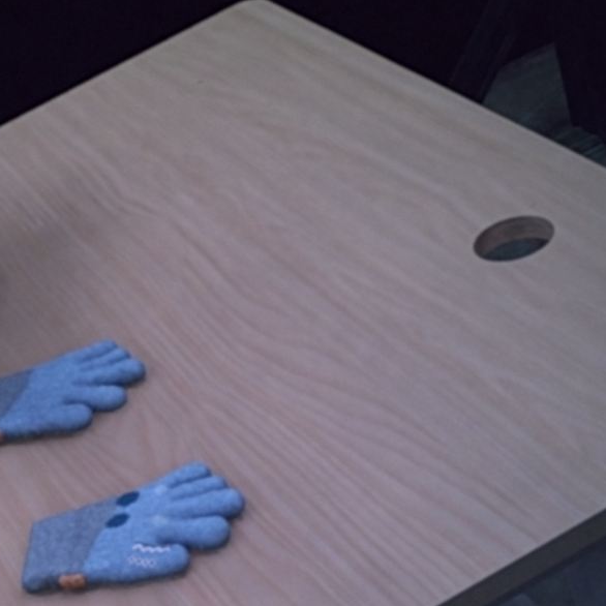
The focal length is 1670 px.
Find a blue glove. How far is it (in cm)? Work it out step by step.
Location: (175, 519)
Endpoints: (21, 579), (243, 496)
Span in the image = √((243 - 21)² + (579 - 496)²) = 237 px
Real span ≈ 13.3 cm
Depth = focal length · real span / span in the image = 1670 · 13.3 / 237 = 93.7 cm
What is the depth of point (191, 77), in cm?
143.1
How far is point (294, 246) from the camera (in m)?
1.144
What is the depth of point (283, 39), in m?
1.423
